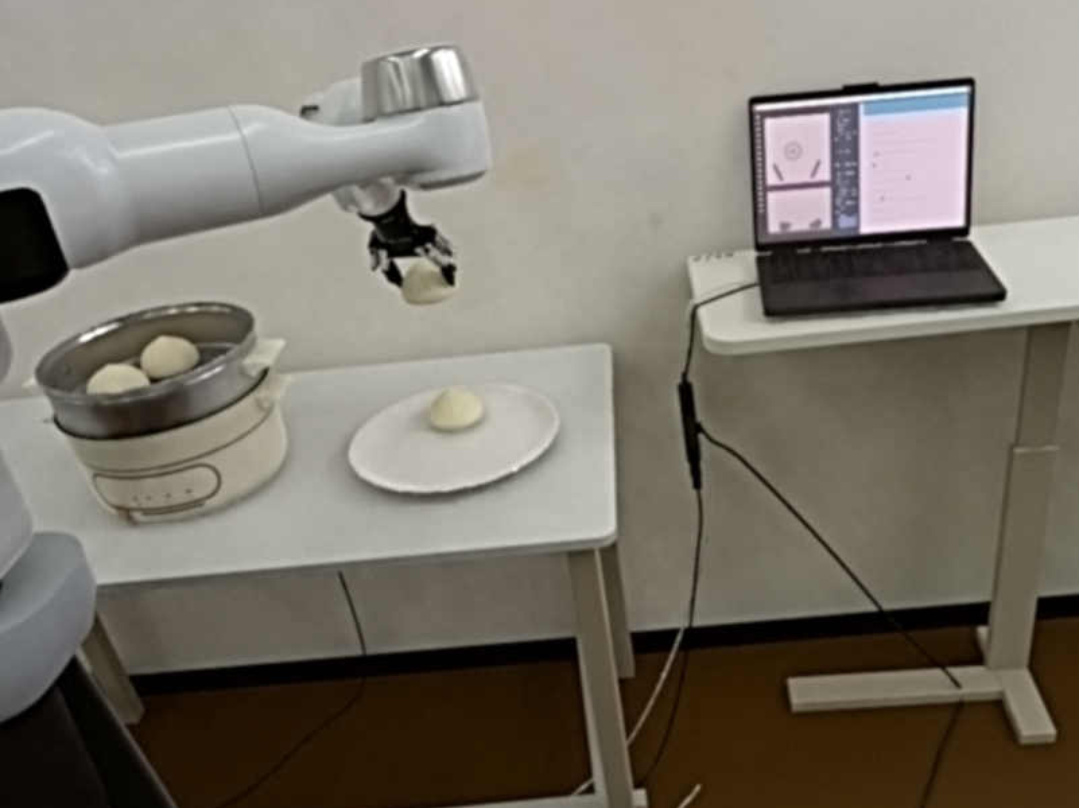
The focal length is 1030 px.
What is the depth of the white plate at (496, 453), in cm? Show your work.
Physical size ≈ 31.6 cm
Opposite edges: (348, 458), (557, 417)
Size in the image = √((557 - 348)² + (458 - 417)²) = 213 px
Distance from the camera = focal length × physical size / size in the image = 1030 × 31.6 / 213 = 152.8 cm
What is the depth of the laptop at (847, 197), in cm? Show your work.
Physical size ≈ 34.5 cm
Opposite edges: (753, 204), (972, 189)
Size in the image = √((972 - 753)² + (204 - 189)²) = 220 px
Distance from the camera = focal length × physical size / size in the image = 1030 × 34.5 / 220 = 161.5 cm
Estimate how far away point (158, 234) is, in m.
0.781
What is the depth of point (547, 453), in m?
1.522
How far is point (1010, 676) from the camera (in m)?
2.016
